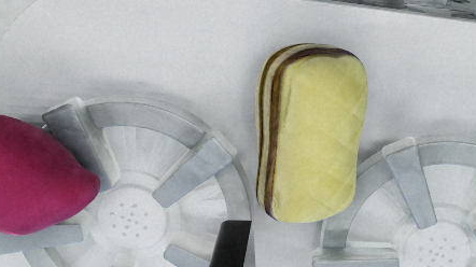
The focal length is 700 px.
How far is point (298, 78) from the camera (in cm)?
31.1
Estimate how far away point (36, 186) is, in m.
0.320
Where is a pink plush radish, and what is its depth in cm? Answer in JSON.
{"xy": [21, 191], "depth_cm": 31.8}
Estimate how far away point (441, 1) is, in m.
0.457
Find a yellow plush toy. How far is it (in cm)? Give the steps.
Pixel: (299, 121)
Opposite edges: (311, 43), (311, 221)
Size in pixels = 221 − 43 = 178 px
Physical size ≈ 8.5 cm
Distance from the camera = focal length × physical size / size in pixels = 700 × 8.5 / 178 = 33.4 cm
